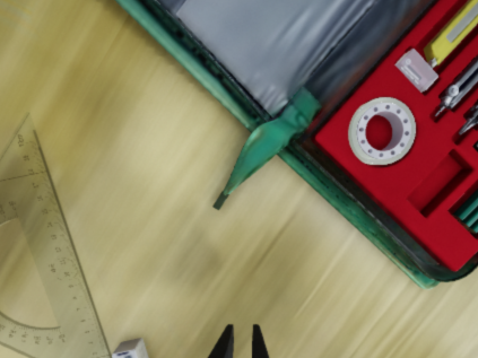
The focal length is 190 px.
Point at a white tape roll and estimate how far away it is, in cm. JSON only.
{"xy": [376, 107], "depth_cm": 12.2}
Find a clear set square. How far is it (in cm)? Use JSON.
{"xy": [51, 244], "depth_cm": 13.9}
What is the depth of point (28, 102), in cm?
13.0
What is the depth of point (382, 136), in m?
0.134
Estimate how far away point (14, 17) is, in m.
0.124
